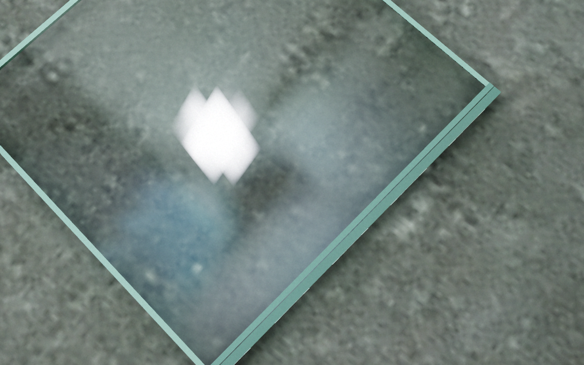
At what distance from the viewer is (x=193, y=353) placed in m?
0.16

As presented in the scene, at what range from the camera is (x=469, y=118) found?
17.1 cm

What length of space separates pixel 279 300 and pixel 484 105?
0.231 ft

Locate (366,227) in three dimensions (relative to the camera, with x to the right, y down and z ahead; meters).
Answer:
(0.018, 0.011, 0.165)

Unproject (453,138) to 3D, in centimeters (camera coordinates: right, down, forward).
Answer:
(4.0, -1.1, 17.0)

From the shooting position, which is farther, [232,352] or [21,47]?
[21,47]

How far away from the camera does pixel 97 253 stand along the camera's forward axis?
166 mm

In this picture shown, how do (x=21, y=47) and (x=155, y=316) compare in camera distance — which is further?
(x=21, y=47)

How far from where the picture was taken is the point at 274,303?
0.527 ft

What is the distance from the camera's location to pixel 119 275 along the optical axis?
0.16 meters

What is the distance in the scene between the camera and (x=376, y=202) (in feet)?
0.55

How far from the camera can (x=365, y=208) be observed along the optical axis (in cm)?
16.6

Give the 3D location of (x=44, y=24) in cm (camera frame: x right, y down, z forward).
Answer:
(-6.6, -4.2, 18.3)

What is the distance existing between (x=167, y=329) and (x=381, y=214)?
5.8cm

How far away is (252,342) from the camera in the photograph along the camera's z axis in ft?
0.52

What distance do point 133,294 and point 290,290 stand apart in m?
0.04

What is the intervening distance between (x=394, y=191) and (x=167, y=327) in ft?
0.21

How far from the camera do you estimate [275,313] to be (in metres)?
0.16

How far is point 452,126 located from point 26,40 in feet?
0.37

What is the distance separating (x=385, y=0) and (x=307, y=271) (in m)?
0.07
